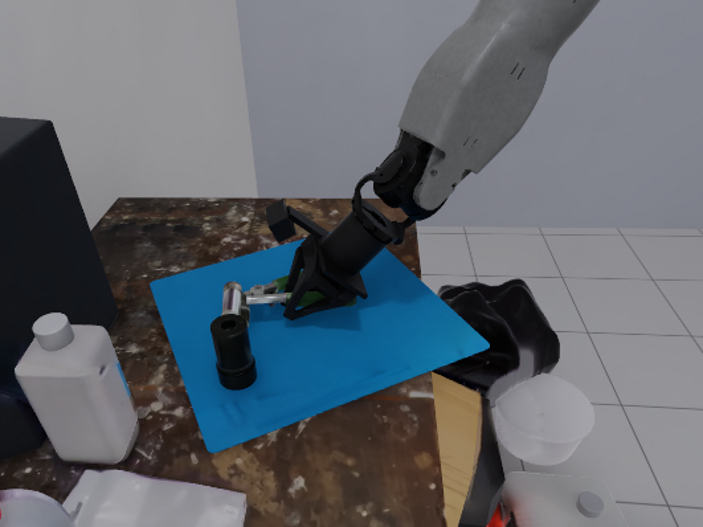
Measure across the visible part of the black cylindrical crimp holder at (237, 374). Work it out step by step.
Real size ≈ 9.0 cm
Edges: (227, 313), (240, 390)
Size in pixels = √((240 - 227)² + (390 - 313)²) = 78 px
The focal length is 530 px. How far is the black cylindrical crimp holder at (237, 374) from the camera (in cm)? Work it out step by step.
Depth = focal length × real size / size in pixels = 530 × 9.0 / 78 = 61.2 cm
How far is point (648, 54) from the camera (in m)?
1.769
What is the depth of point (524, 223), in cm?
219.3
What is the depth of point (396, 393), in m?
0.583
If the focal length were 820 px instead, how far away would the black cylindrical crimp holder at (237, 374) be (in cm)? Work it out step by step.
Depth = focal length × real size / size in pixels = 820 × 9.0 / 78 = 94.6 cm
